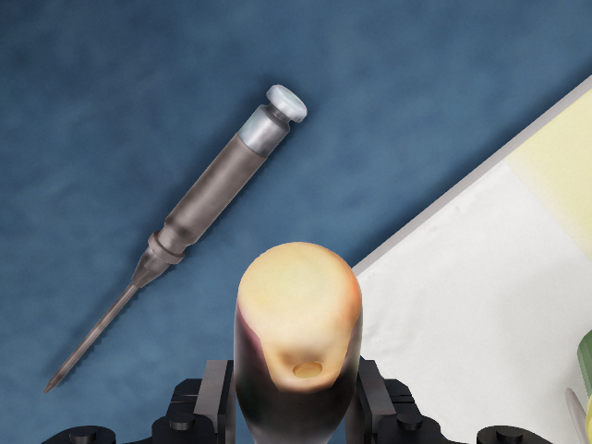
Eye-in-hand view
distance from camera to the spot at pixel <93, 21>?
30.2 centimetres.
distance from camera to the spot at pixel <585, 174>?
31.0 centimetres.
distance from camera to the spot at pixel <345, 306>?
15.7 centimetres.
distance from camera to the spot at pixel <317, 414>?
17.6 centimetres.
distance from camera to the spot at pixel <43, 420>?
37.3 centimetres.
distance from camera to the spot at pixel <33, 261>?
34.1 centimetres.
